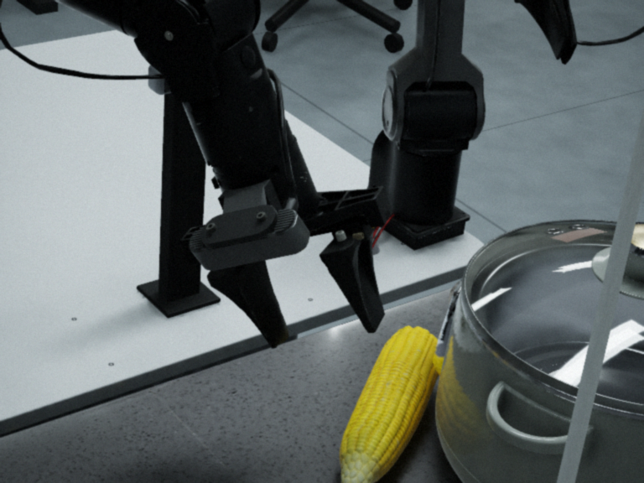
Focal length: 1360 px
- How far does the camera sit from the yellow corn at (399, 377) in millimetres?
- Around 975 mm
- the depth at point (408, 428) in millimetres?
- Around 954 mm
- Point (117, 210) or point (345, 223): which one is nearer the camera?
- Point (345, 223)
